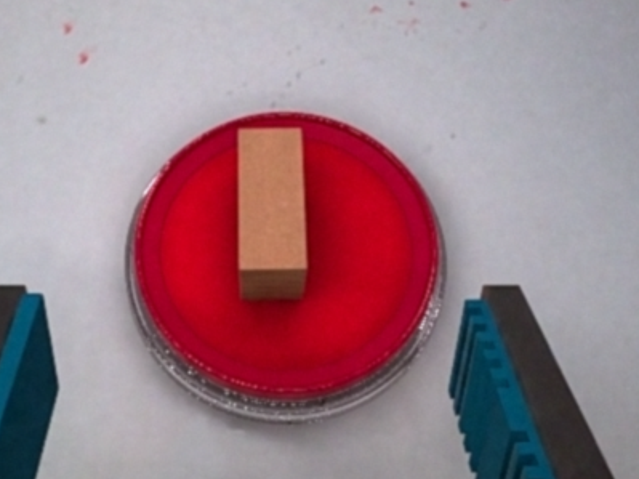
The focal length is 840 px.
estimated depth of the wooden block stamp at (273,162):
0.190 metres
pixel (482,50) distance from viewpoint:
0.250 metres
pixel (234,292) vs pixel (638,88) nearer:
Pixel (234,292)
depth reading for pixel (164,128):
0.235 metres
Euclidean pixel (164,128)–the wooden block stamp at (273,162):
0.058 metres
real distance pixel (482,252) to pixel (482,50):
0.064 metres
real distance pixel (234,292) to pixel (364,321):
0.032 metres
